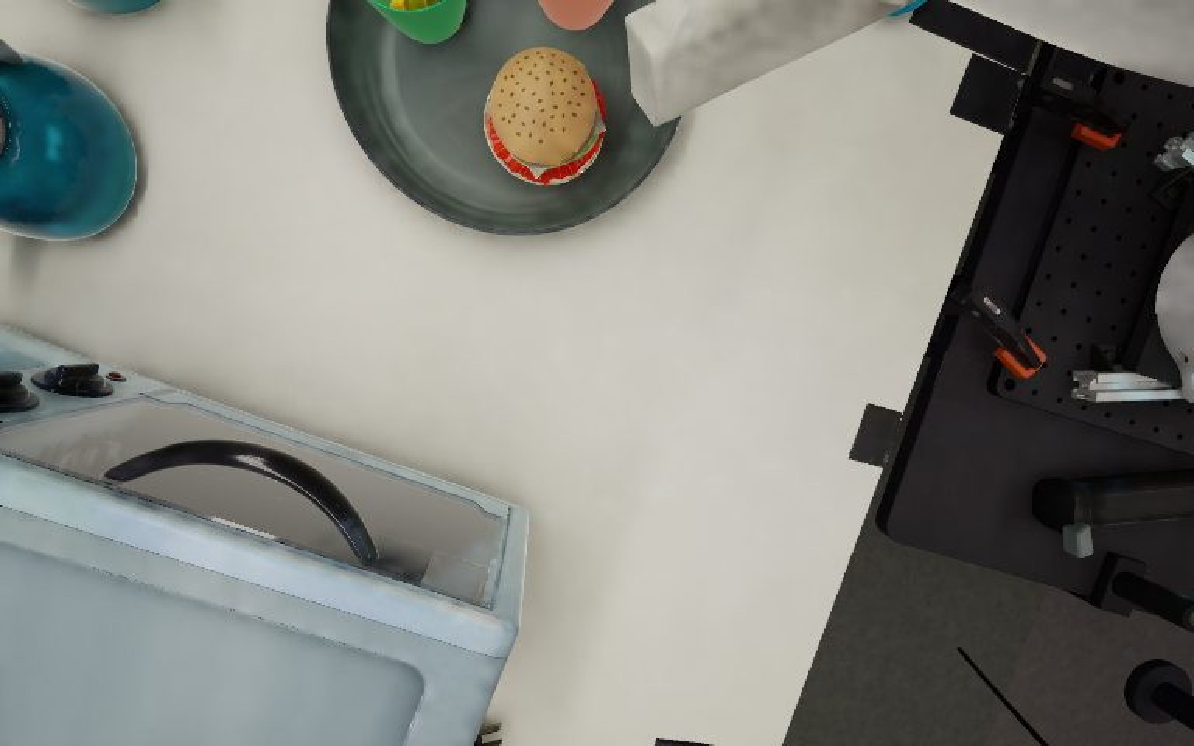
From the image, the width of the toy burger is estimated at 0.078 m.
Between the black cylinder and the teal kettle located at x=45, y=123, the lens is nearest to the teal kettle.
